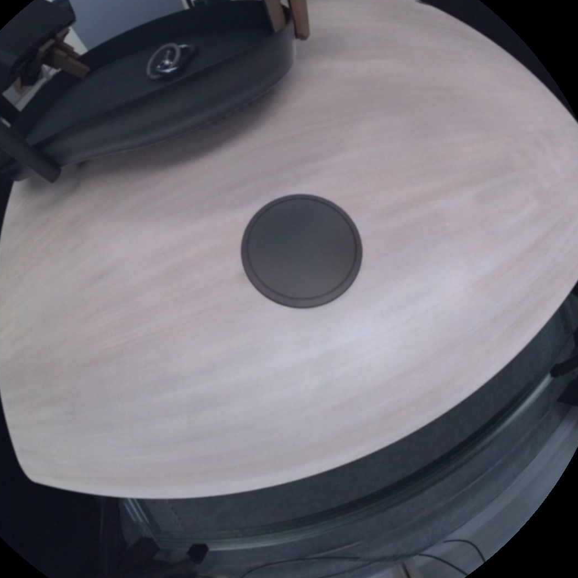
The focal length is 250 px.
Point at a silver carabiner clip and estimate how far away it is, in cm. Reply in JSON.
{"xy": [192, 52], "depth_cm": 11.5}
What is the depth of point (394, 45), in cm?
13.2
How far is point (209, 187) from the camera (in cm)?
11.3
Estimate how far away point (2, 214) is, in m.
0.826
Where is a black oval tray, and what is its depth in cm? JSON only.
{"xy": [124, 116], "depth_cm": 8.0}
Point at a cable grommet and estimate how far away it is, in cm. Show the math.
Location: (305, 259)
Endpoints: (240, 251), (362, 251)
Apparent span = 362 − 240 = 122 px
Physical span ≈ 4.9 cm
Distance = focal length × physical span ÷ apparent span = 250 × 4.9 ÷ 122 = 10.0 cm
